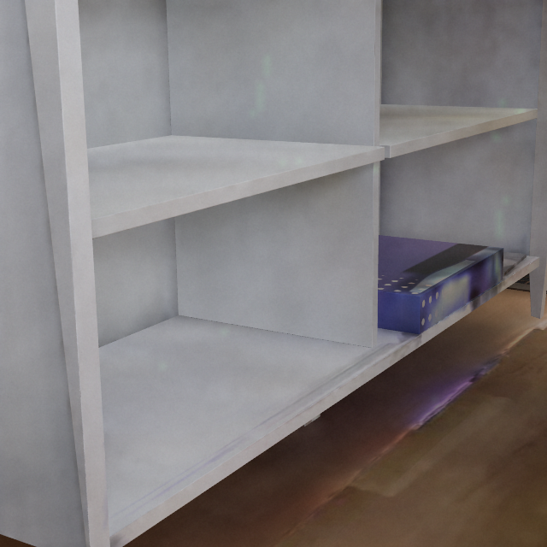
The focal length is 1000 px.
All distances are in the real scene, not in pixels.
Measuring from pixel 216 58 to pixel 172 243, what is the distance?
0.25m

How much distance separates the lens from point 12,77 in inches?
27.11

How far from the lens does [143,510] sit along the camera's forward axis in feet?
2.64

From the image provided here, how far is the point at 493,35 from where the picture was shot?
1.62m

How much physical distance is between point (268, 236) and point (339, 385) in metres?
0.25

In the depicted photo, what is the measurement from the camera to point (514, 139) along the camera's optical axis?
1639 mm

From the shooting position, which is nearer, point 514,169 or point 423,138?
point 423,138

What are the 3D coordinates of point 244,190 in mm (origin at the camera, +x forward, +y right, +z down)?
(898, -26, -75)

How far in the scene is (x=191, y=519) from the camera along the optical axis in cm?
106.0

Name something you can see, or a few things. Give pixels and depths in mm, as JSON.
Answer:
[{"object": "box", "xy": [407, 302], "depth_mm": 1249}]

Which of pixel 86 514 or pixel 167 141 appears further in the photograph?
pixel 167 141

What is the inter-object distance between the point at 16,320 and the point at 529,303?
130.0 cm

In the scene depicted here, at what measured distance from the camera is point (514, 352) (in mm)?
1581

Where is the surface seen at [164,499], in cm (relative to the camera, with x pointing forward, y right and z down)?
(82.4, -9.0, 18.7)

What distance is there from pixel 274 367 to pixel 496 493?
284 millimetres

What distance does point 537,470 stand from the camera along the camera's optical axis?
1.16 m

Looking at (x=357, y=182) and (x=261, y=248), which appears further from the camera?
(x=261, y=248)

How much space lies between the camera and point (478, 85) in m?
1.65
